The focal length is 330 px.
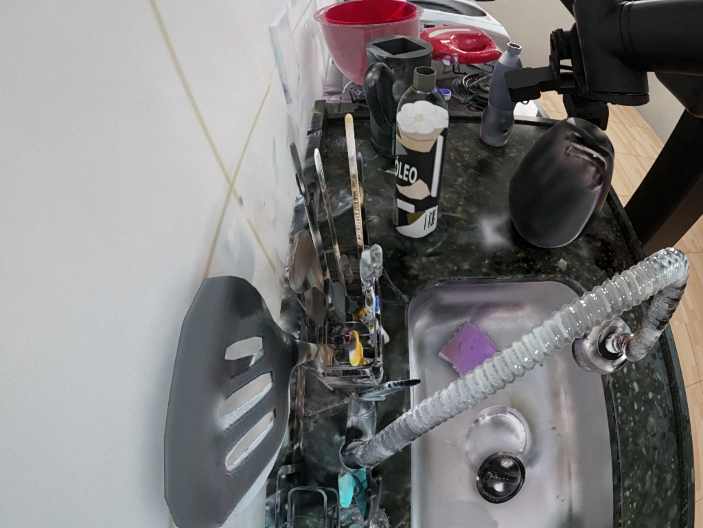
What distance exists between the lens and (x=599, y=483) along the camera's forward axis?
30.2 cm

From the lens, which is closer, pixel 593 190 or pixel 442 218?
pixel 593 190

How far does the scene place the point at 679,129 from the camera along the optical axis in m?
0.491

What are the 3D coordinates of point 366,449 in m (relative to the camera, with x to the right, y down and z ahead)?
(0.008, 0.096, 0.154)

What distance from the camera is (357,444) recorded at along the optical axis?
27.5 cm

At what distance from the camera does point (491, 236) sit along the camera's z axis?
0.474m

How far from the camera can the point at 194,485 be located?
0.126 meters

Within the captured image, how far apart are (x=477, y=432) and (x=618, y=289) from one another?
1.431ft

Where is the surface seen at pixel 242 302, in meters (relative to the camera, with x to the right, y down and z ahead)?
(-0.067, 0.024, 0.198)

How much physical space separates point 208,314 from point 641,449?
52.8 centimetres

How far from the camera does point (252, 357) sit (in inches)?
7.81

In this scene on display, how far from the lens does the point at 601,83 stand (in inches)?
9.47

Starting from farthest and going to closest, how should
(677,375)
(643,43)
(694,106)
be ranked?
(694,106) > (677,375) > (643,43)

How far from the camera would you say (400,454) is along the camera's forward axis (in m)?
0.331

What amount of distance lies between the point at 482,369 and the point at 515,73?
455 millimetres

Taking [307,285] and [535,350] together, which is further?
[307,285]

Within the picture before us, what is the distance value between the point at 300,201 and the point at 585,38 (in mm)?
430
